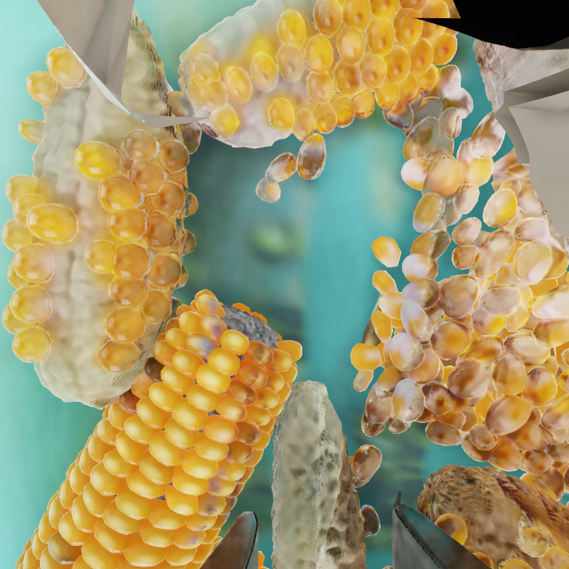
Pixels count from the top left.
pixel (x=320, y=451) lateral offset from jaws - left 1 mm
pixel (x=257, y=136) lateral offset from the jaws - left 16 mm
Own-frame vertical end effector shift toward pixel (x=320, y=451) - up
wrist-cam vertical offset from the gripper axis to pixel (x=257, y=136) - up 90 mm
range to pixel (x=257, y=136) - 87 mm
